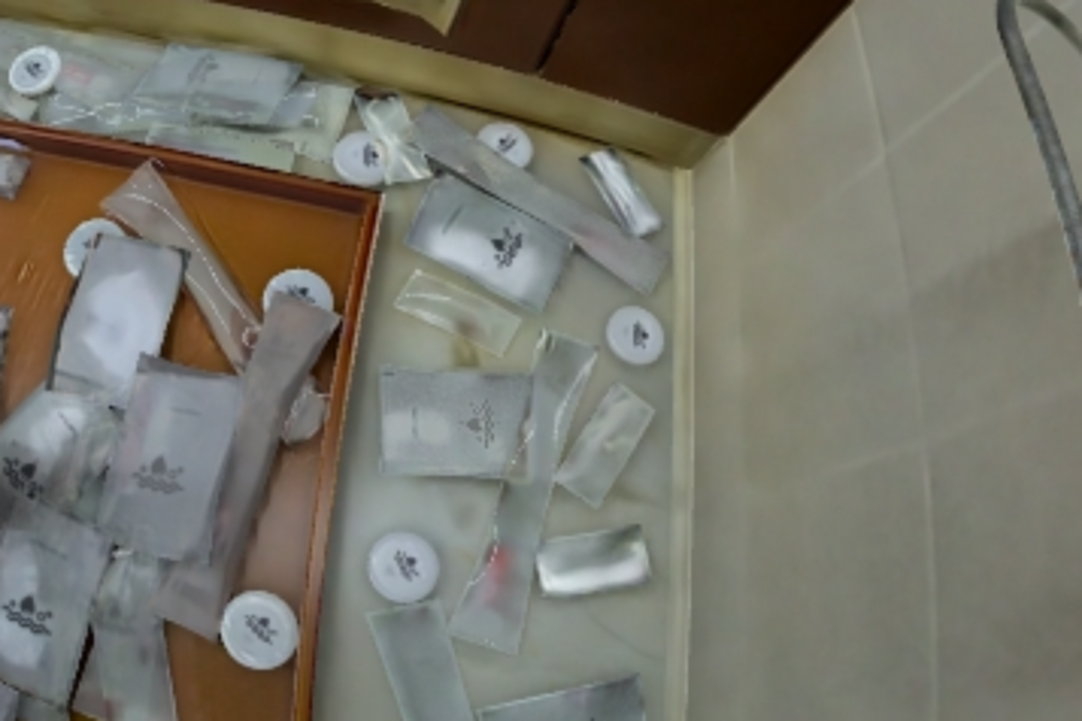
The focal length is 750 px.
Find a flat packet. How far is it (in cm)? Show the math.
Position in the image: (471, 425)
Opposite edges: (382, 419), (517, 424)
Apparent size = √((517 − 382)² + (424 − 419)²) = 135 px
Physical size ≈ 8.3 cm
Distance from the camera = focal length × physical size / apparent size = 750 × 8.3 / 135 = 46.1 cm
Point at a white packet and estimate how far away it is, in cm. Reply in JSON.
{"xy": [31, 437], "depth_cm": 34.2}
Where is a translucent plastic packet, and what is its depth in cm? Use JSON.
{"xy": [116, 113], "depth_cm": 42.6}
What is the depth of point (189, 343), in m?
0.406
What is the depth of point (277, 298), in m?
0.418
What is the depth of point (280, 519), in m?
0.391
